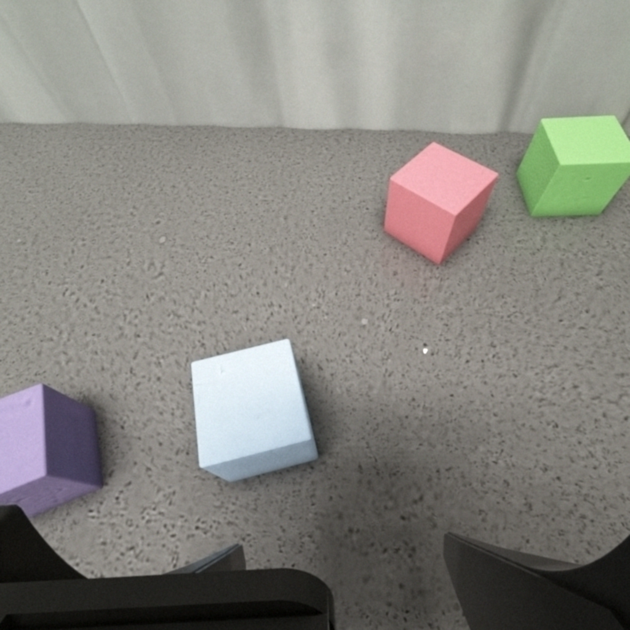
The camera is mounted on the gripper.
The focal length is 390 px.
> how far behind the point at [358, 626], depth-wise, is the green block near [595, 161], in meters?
0.079
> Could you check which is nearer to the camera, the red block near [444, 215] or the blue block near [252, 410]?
blue block
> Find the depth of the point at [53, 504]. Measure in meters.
0.226
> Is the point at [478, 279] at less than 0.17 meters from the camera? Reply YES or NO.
NO
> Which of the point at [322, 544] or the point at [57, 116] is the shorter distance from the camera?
point at [322, 544]
